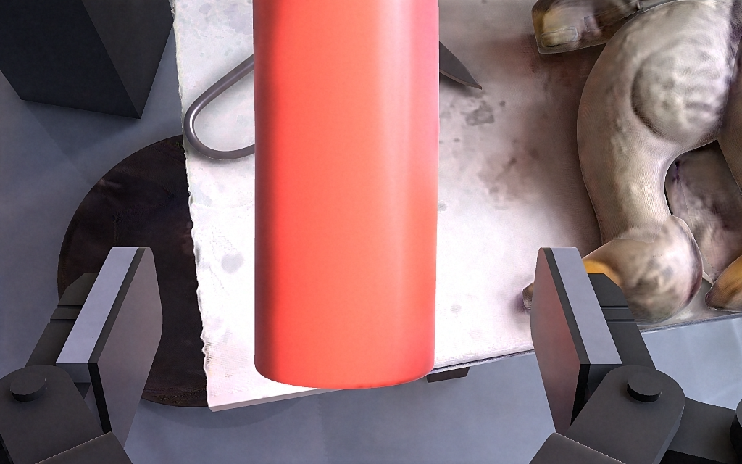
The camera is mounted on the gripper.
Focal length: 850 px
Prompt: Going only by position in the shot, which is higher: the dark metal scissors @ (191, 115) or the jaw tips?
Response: the dark metal scissors @ (191, 115)

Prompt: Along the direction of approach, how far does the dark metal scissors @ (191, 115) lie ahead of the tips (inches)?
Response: 7.8 inches

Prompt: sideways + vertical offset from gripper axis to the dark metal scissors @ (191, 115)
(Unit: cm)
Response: left 7.3 centimeters and down 5.2 centimeters

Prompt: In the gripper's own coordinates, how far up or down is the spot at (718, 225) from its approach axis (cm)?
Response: down 8.1 centimeters

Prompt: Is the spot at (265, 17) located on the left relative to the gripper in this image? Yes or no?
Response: yes

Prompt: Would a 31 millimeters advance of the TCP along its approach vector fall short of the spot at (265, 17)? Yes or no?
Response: no

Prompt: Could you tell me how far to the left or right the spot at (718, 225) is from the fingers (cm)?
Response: right 14.7 centimeters

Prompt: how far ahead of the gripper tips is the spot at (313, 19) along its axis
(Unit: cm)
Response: 1.3 centimeters

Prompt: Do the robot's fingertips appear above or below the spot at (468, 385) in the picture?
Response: above

